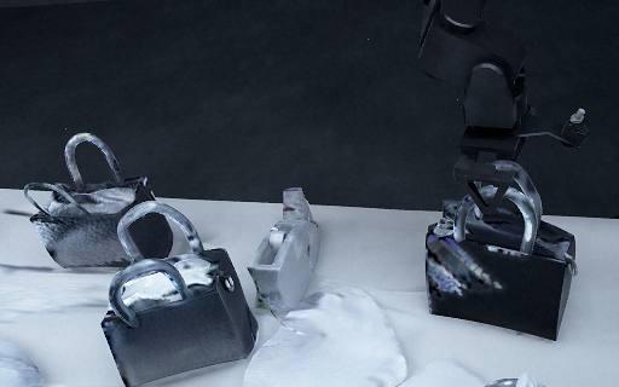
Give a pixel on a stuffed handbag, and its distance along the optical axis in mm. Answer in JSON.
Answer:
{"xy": [71, 220], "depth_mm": 1060}

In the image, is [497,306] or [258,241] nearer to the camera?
[497,306]

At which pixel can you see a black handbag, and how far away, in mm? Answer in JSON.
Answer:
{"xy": [481, 258], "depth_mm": 832}

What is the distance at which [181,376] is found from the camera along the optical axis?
0.924m

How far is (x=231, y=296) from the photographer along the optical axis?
35.75 inches

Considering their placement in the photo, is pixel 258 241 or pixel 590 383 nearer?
pixel 590 383

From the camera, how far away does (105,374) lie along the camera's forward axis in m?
0.953

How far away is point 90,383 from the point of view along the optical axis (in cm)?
94.3

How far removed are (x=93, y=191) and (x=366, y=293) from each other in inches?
21.15

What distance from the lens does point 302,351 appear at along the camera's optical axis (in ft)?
2.969

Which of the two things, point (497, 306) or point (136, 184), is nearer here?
point (497, 306)

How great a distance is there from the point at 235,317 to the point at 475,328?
1.153 ft

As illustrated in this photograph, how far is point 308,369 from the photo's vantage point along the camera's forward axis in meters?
0.883

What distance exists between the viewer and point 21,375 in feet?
3.055

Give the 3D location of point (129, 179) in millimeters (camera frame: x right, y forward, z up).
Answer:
(-328, 1124, 25)

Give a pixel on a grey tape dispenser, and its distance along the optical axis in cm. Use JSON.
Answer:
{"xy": [296, 250], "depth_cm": 101.1}

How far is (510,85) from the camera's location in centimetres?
68.0

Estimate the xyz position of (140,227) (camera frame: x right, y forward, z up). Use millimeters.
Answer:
(-303, 1105, -62)

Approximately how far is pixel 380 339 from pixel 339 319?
0.071 m

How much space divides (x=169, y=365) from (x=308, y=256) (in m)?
0.285
